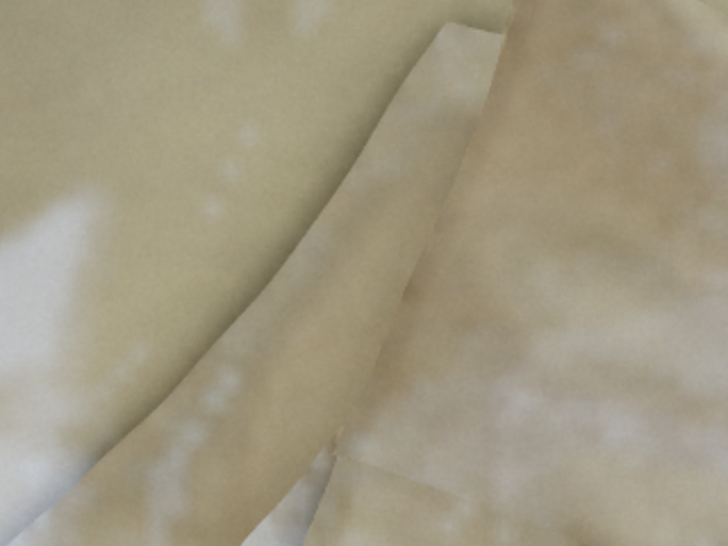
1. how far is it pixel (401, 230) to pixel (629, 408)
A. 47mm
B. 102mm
B. 102mm
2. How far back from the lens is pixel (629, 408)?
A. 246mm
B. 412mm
A. 246mm
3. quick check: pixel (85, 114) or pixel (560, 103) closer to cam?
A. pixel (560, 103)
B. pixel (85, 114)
A. pixel (560, 103)
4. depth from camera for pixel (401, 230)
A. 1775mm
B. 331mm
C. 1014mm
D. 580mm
B. 331mm
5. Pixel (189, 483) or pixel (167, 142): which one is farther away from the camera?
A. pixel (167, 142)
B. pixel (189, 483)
A. pixel (167, 142)
